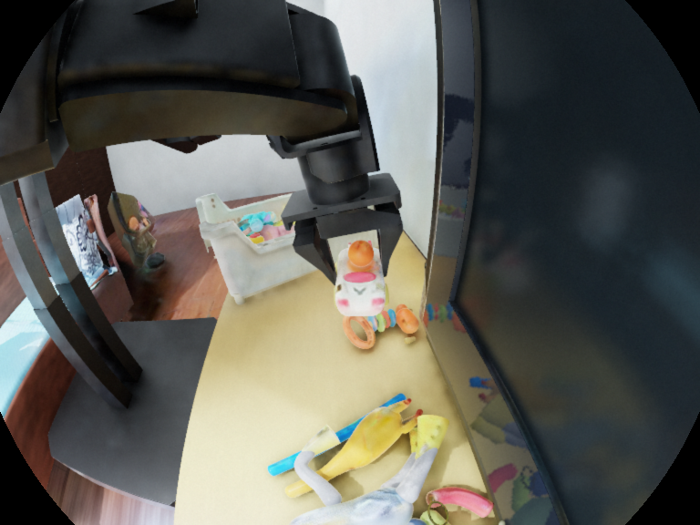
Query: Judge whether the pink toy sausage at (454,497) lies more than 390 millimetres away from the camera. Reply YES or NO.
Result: NO
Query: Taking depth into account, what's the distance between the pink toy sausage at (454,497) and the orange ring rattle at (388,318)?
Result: That's roughly 260 millimetres.
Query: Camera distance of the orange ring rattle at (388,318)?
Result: It's 379 millimetres away.
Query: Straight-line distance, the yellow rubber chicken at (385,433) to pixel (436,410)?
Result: Close to 84 millimetres.
